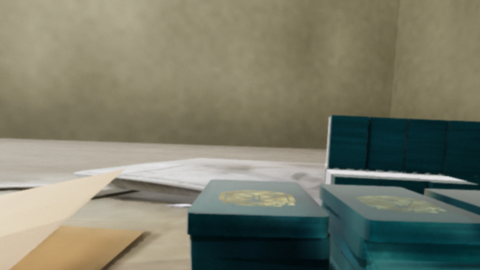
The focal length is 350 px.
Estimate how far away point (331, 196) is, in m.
0.177
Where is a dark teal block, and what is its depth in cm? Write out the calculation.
Location: (388, 142)
Opposite edges: (384, 170), (388, 118)
Size in the image = √((388 − 384)² + (170 − 118)²) = 52 px
Real size ≈ 6.5 cm
Distance from the camera = focal length × real size / size in the image = 350 × 6.5 / 52 = 43.8 cm
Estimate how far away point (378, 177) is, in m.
0.366
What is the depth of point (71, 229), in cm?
34.5
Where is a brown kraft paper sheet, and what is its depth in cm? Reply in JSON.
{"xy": [30, 232], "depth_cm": 22.2}
